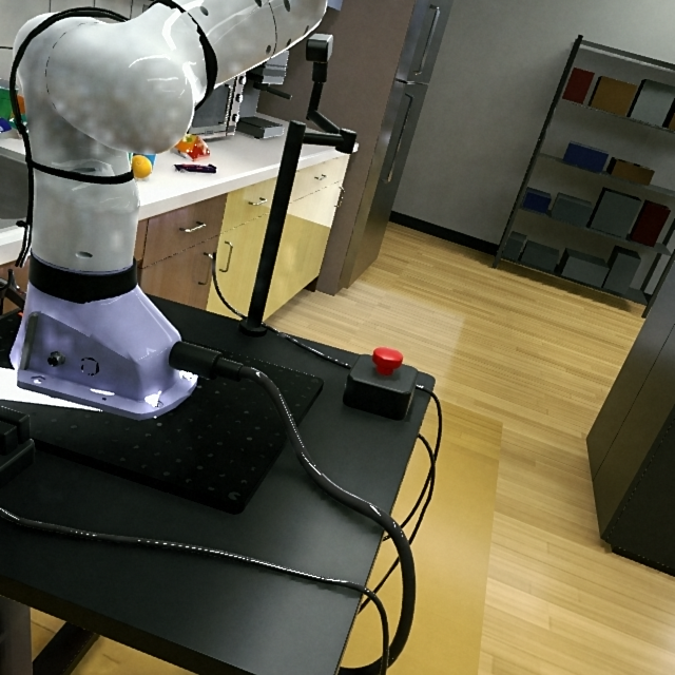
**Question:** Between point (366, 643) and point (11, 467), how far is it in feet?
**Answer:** 4.1

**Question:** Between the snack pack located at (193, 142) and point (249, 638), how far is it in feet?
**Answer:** 5.9

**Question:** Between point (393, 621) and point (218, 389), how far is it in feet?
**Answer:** 3.8

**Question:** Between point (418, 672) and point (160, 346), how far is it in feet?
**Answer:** 4.0

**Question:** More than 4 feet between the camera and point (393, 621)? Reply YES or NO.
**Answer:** YES.

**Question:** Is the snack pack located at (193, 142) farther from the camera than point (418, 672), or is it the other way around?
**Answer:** snack pack located at (193, 142)

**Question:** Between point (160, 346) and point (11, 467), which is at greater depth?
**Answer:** point (160, 346)

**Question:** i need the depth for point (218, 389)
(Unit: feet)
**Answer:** 2.8

